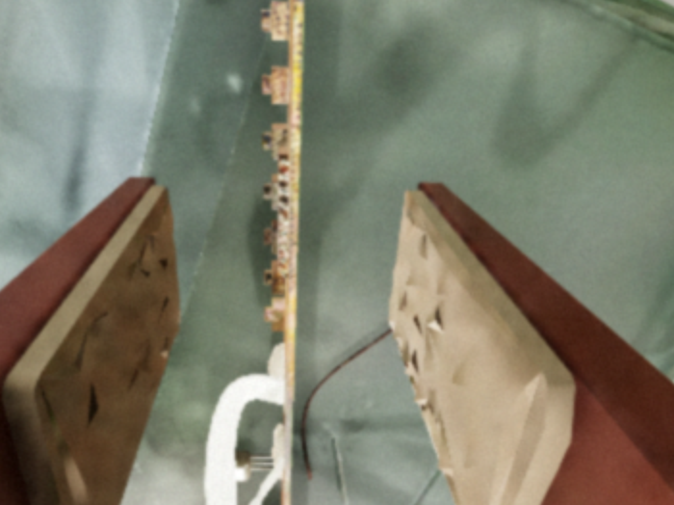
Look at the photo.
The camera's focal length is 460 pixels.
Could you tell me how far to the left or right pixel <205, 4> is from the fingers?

Left 0.5 inches

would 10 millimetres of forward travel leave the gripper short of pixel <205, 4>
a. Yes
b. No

a. Yes

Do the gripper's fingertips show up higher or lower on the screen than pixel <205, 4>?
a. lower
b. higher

a. lower

